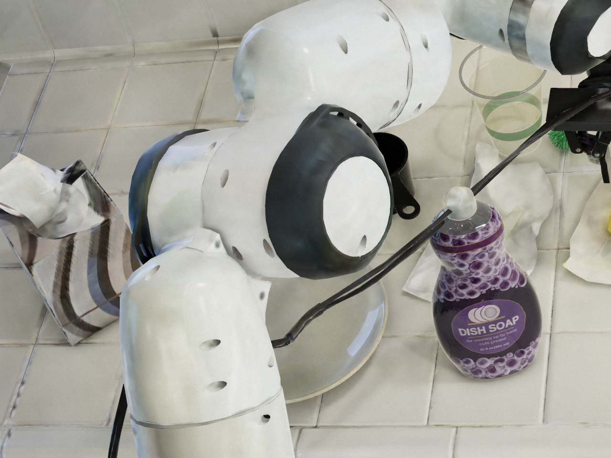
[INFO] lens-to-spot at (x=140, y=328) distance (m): 1.11
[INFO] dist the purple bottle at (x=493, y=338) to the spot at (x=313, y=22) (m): 0.47
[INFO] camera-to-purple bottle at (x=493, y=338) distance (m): 1.54
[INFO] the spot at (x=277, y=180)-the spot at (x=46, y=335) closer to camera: spot at (x=277, y=180)
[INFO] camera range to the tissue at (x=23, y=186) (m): 1.70
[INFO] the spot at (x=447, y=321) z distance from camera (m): 1.52
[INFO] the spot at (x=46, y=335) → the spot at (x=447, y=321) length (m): 0.48
